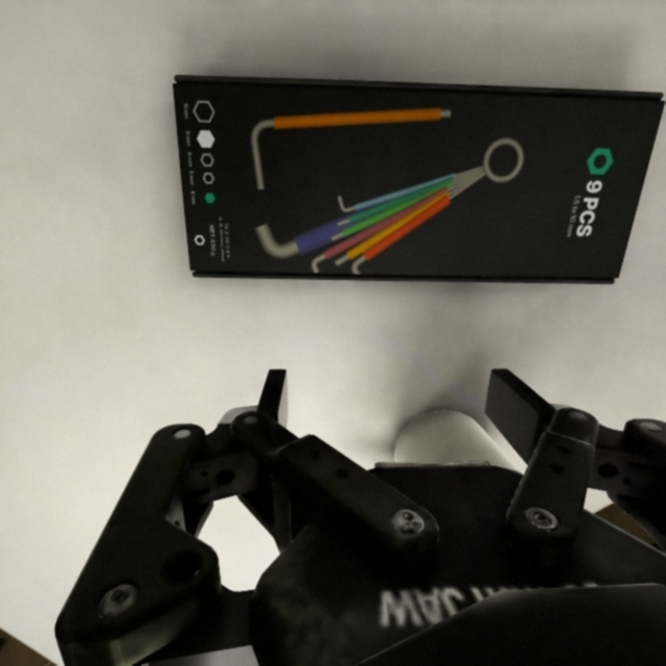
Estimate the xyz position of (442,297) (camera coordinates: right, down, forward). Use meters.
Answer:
(0.073, -0.024, 0.253)

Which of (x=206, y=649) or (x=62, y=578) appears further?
(x=62, y=578)

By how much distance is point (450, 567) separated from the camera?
0.069 metres

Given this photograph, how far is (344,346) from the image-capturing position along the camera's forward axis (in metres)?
0.261

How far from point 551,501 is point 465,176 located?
170 millimetres

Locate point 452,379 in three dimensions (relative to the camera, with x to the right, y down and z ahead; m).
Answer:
(0.085, 0.033, 0.272)

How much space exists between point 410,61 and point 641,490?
0.223 meters

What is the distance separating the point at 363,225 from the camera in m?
0.205

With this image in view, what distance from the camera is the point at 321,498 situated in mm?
81

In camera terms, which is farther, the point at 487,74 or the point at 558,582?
the point at 487,74

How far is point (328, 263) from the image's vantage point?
0.211 m

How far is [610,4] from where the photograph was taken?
0.670ft

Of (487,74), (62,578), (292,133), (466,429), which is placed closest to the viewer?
(292,133)

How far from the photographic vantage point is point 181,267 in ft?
0.790

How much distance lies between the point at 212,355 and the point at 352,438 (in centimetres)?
11.8

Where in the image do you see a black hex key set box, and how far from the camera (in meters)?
(364, 177), 0.197 meters

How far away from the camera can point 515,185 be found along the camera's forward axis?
201 millimetres

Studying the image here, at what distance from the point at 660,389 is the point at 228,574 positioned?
1.217 feet
